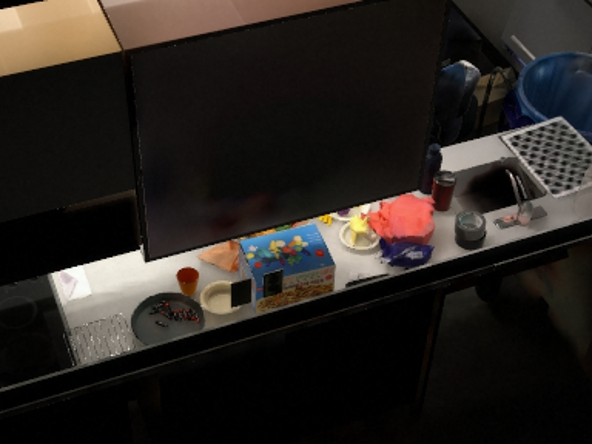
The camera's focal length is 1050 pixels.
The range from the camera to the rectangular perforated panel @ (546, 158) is 14 ft.
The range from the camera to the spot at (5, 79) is 8 ft.
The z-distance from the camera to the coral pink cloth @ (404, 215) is 13 ft.
